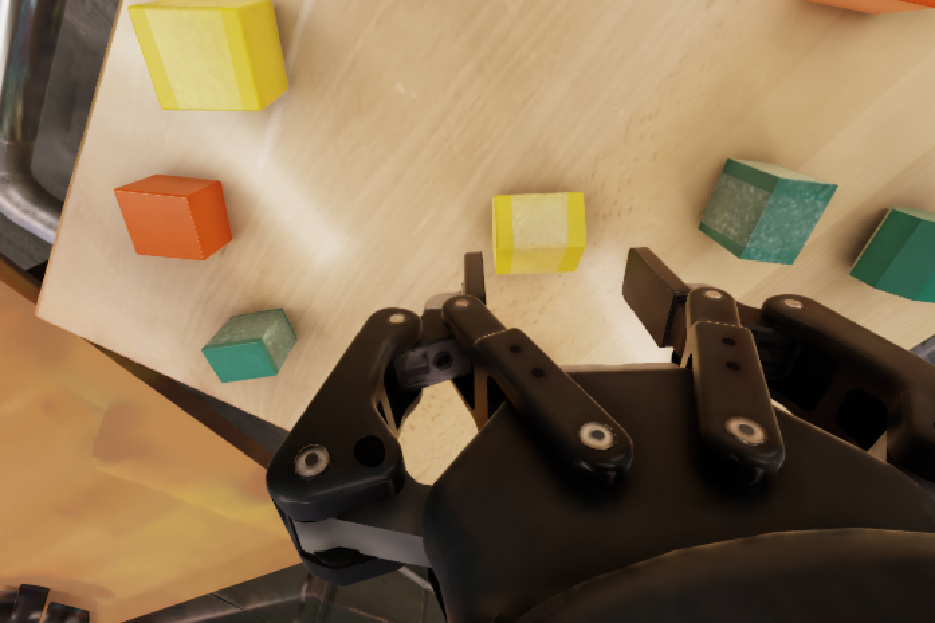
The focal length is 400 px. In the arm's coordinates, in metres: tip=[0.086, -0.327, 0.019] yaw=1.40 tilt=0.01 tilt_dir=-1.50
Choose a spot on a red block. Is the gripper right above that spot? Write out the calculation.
Red block: at (148, 202)
Where the gripper would land: (543, 249)
Gap right in the image ≈ -0.175 m
Gap up in the image ≈ 0.026 m
Image right, in the arm's axes = (cos(yaw), sin(yaw)) = (cos(1.40), sin(1.40)) = (0.170, 0.985)
Image up, in the arm's axes = (-sin(yaw), cos(yaw)) = (-0.985, 0.170)
Move = gap right · image right + gap up · image up = -0.175 · (0.170, 0.985) + 0.026 · (-0.985, 0.170) = (-0.055, -0.168) m
Target = tip + move = (0.086, -0.327) + (-0.055, -0.168) = (0.031, -0.495) m
Length of the move = √((-0.055)² + (-0.168)²) = 0.177 m
Lined up (within 0.02 m)? 0.177 ≥ 0.02, so no
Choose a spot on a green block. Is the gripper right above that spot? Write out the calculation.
Green block: at (911, 235)
Where the gripper would land: (543, 249)
Gap right in the image ≈ 0.177 m
Gap up in the image ≈ -0.005 m (measured parallel to the ground, though from here the point appears above the landing spot)
Image right, in the arm's axes = (cos(yaw), sin(yaw)) = (cos(1.40), sin(1.40)) = (0.170, 0.985)
Image up, in the arm's axes = (-sin(yaw), cos(yaw)) = (-0.985, 0.170)
Move = gap right · image right + gap up · image up = 0.177 · (0.170, 0.985) + (-0.005) · (-0.985, 0.170) = (0.035, 0.173) m
Target = tip + move = (0.086, -0.327) + (0.035, 0.173) = (0.121, -0.154) m
Length of the move = √(0.035² + 0.173²) = 0.177 m
Lined up (within 0.02 m)? 0.177 ≥ 0.02, so no
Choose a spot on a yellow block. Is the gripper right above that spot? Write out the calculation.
Yellow block: at (189, 40)
Where the gripper would land: (543, 249)
Gap right in the image ≈ -0.131 m
Gap up in the image ≈ 0.084 m
Image right, in the arm's axes = (cos(yaw), sin(yaw)) = (cos(1.40), sin(1.40)) = (0.170, 0.985)
Image up, in the arm's axes = (-sin(yaw), cos(yaw)) = (-0.985, 0.170)
Move = gap right · image right + gap up · image up = -0.131 · (0.170, 0.985) + 0.084 · (-0.985, 0.170) = (-0.105, -0.115) m
Target = tip + move = (0.086, -0.327) + (-0.105, -0.115) = (-0.019, -0.442) m
Length of the move = √((-0.105)² + (-0.115)²) = 0.156 m
Lined up (within 0.02 m)? 0.156 ≥ 0.02, so no
